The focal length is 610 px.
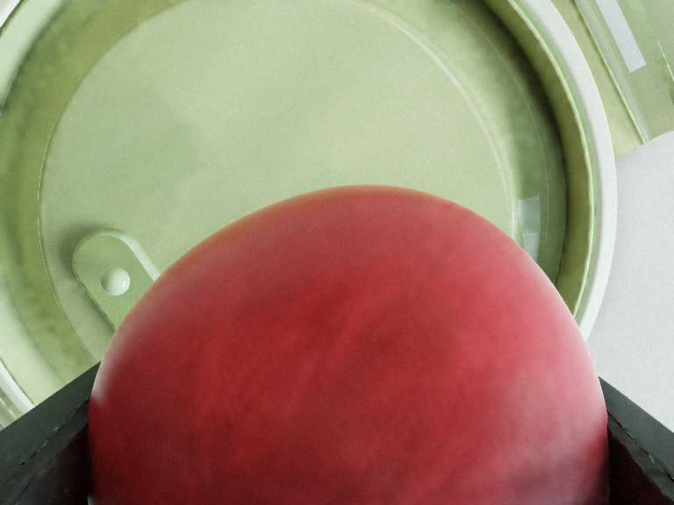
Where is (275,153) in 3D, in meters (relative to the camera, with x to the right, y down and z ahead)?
(-0.014, -0.023, 0.141)

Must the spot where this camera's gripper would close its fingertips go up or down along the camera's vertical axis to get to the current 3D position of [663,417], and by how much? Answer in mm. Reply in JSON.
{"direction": "down", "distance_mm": 25}

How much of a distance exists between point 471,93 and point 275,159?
4.7 cm

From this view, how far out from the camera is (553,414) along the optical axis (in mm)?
64

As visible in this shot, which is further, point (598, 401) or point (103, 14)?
point (103, 14)

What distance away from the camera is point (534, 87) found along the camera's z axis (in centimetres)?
14.6

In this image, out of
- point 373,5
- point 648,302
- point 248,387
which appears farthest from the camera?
point 648,302

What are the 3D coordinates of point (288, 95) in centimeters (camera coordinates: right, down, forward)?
(-1.1, -3.6, 13.8)

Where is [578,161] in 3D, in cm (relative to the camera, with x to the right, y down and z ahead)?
(5.6, -2.1, 14.2)

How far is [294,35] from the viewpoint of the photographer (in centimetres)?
13.6

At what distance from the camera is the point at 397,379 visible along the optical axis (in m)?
0.060

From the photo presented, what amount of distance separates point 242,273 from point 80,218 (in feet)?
0.304

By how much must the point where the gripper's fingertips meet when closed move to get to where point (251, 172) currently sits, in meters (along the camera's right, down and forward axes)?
(-0.022, -0.039, 0.043)

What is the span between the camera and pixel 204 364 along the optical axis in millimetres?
63

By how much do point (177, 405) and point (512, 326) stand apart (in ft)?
0.117

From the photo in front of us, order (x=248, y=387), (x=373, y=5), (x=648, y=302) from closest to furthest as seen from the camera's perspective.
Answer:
(x=248, y=387)
(x=373, y=5)
(x=648, y=302)

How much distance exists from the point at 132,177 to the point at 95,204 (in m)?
0.012

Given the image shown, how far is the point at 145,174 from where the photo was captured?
0.143 meters

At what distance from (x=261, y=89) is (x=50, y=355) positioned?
0.297 feet

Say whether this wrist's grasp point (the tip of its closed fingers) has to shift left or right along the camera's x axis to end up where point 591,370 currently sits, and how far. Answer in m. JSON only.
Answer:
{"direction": "right", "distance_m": 0.029}

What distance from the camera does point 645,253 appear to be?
15.8cm

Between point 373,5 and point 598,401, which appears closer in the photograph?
point 598,401

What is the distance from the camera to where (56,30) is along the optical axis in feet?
0.468

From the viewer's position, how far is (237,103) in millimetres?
139

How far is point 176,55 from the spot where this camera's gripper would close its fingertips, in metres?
0.084

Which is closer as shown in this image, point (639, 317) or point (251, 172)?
point (251, 172)
